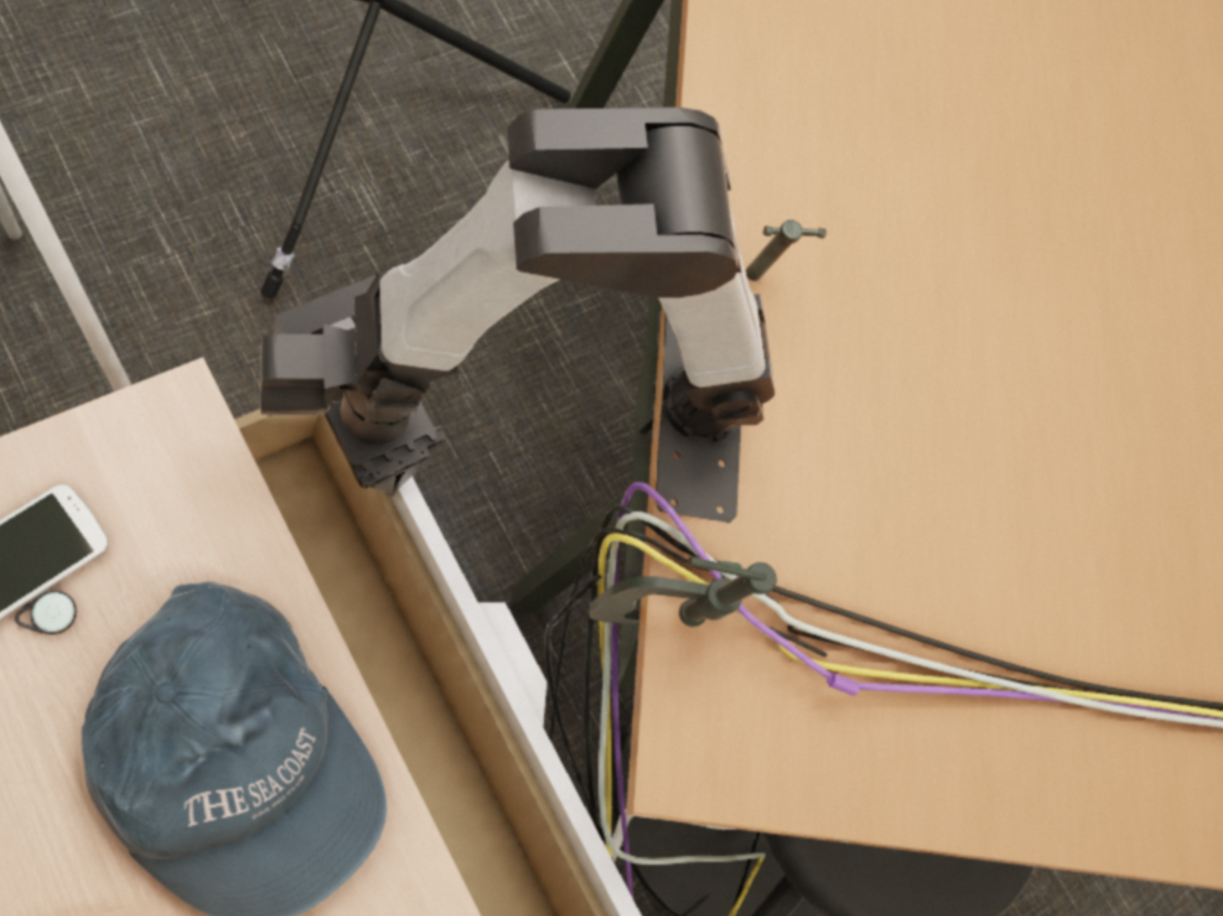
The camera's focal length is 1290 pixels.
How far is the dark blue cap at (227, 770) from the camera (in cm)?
93.7
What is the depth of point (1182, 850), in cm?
103.9
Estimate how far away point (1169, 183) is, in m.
1.282
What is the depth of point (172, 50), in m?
1.946
